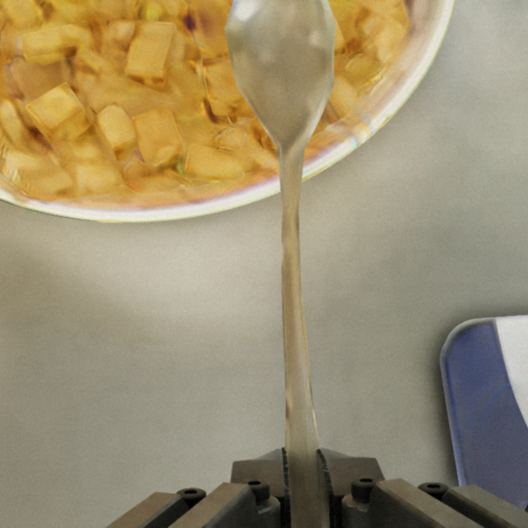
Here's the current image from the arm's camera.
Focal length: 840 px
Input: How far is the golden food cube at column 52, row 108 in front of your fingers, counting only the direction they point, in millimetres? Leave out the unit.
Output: 90
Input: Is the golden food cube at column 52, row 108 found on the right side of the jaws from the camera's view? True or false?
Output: False
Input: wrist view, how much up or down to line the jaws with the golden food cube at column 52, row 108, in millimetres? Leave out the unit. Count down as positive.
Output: -109
